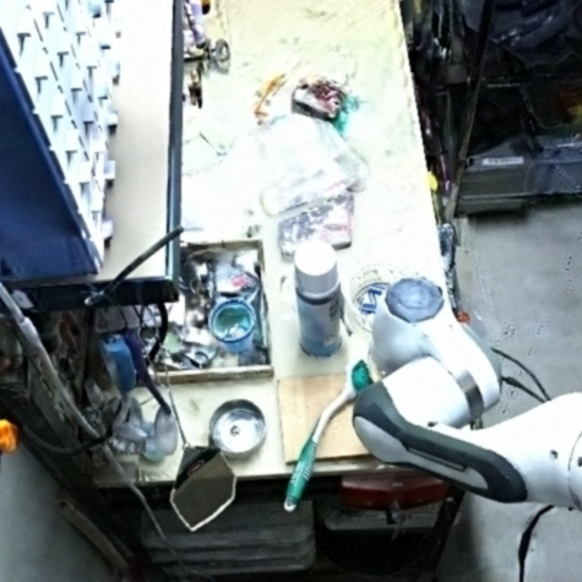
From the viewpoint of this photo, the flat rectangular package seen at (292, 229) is 1.55 metres away.
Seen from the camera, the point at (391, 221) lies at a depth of 1.57 metres.
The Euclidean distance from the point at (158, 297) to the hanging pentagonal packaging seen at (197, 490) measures 0.51 metres.
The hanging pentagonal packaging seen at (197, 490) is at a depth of 1.31 metres.
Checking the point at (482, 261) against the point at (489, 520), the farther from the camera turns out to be the point at (482, 261).
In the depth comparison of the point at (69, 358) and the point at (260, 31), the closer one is the point at (69, 358).
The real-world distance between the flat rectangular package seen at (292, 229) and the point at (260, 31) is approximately 0.52 metres.
